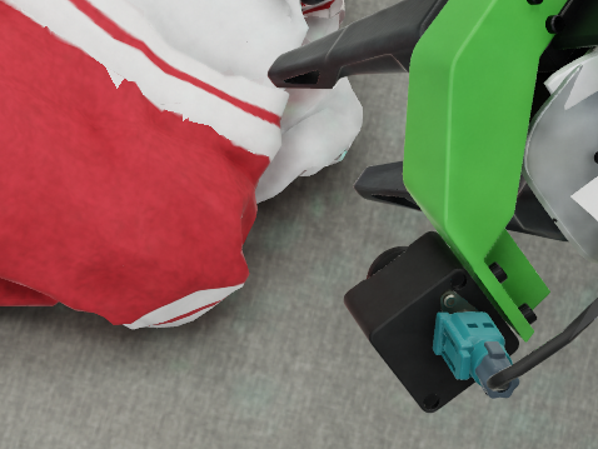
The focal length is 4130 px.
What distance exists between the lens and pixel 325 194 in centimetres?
125.4

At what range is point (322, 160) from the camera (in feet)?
4.036

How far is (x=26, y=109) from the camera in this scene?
1185mm

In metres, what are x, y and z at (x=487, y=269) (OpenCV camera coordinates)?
(0.046, 0.011, 1.012)

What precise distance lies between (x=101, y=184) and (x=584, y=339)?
15.7 centimetres

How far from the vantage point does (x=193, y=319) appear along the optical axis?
4.000 feet

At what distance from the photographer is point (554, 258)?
49.25 inches

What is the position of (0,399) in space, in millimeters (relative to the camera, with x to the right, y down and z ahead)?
(-87, 51, 1208)

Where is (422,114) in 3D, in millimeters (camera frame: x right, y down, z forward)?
(30, -27, 1017)

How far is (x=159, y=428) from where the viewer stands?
120.4cm

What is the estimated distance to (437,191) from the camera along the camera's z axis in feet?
3.303

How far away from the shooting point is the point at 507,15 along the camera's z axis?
3.346ft

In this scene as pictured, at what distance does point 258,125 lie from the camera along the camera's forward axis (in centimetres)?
120.7
